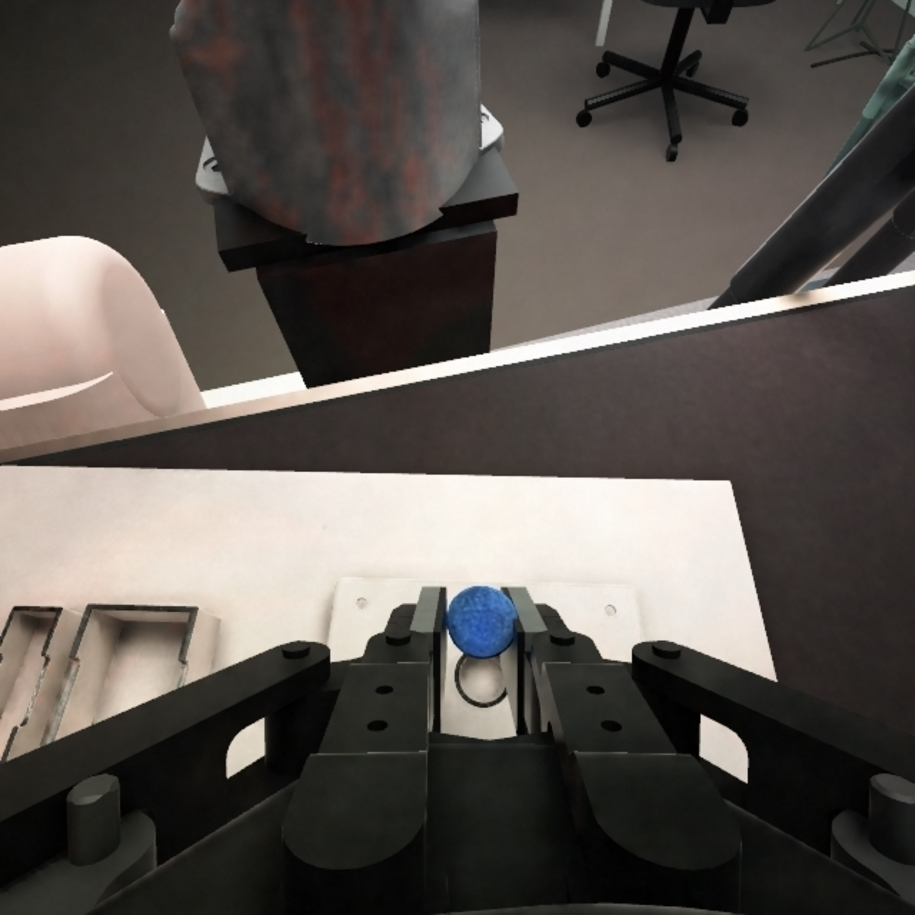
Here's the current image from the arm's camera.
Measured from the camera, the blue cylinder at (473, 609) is 12 centimetres away.
